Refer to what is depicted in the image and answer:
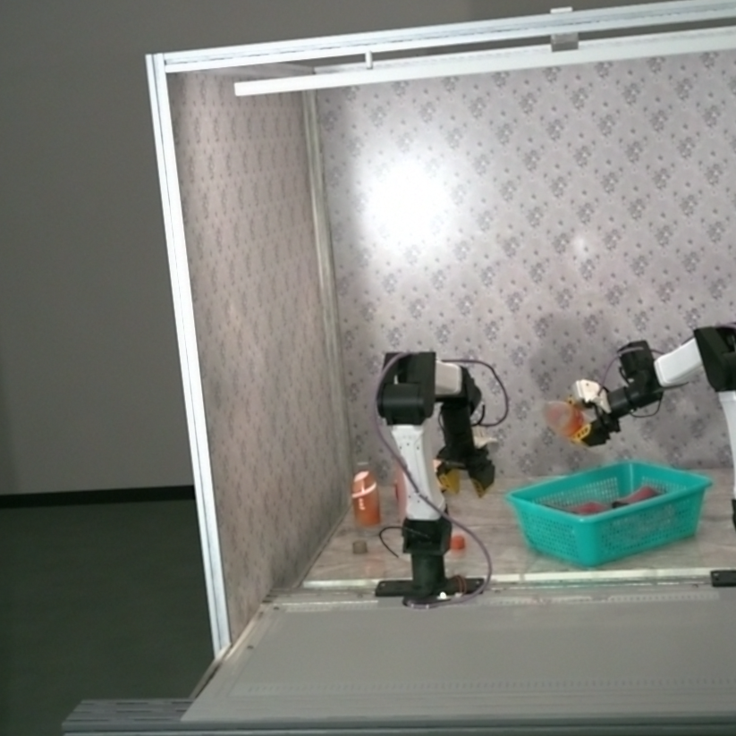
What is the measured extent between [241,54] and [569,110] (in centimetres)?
113.3

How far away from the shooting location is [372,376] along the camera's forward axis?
10.883 feet

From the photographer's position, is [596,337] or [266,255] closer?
[266,255]

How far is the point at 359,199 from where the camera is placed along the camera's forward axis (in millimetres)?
3242

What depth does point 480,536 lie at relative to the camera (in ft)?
9.376

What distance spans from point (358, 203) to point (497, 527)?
0.852 metres

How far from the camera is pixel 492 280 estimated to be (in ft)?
10.576

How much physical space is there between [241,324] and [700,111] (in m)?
1.208

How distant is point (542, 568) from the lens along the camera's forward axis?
262.1cm

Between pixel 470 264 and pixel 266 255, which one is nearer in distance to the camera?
pixel 266 255

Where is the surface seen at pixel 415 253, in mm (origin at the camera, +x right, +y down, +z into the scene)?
(112, -270, 3243)

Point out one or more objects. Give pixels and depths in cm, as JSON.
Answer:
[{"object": "teal plastic basket", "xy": [687, 504], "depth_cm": 276.1}, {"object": "orange-brown bottle", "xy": [361, 498], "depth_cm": 290.3}]

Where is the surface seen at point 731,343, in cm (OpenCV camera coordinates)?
(66.1, -4.4, 249.2)

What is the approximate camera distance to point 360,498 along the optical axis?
2.903 metres

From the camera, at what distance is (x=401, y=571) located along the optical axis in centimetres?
268.2

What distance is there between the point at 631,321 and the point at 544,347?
0.694ft

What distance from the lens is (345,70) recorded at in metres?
3.162

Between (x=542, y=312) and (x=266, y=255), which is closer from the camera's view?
(x=266, y=255)
